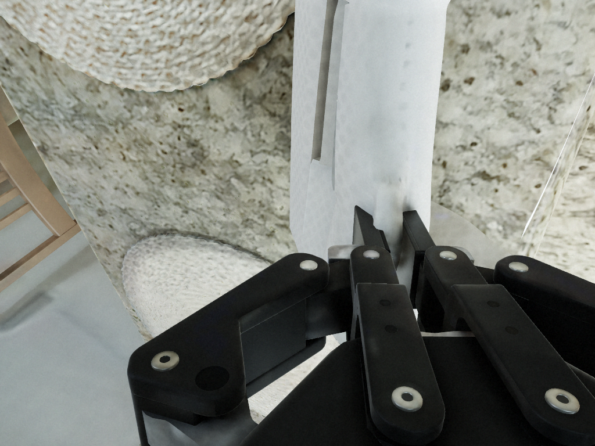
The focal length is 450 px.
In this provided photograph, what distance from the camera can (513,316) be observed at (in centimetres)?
9.5

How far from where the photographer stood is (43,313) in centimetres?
105.1

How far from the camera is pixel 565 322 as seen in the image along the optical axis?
112mm

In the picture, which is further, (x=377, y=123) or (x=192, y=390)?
(x=377, y=123)

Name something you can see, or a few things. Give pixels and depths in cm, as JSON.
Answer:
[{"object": "chair", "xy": [50, 209], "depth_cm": 111.6}]

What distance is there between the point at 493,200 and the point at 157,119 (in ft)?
0.874

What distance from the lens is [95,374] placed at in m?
0.923

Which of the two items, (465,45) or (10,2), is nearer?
(465,45)

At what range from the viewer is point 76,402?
2.895 feet

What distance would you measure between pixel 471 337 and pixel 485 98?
0.189 m

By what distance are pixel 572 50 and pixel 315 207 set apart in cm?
14.6

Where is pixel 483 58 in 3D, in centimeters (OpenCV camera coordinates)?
(9.7, -8.6, 23.6)

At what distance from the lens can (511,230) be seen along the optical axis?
29.8cm

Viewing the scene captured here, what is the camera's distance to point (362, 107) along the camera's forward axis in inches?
6.22

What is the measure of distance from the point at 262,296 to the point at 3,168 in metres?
1.129

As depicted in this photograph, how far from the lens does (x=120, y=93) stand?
37.3 cm

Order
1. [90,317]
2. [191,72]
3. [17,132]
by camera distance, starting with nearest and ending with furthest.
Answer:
[191,72] < [90,317] < [17,132]

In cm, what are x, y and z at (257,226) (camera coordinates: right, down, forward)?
(-3.6, 0.3, 41.1)
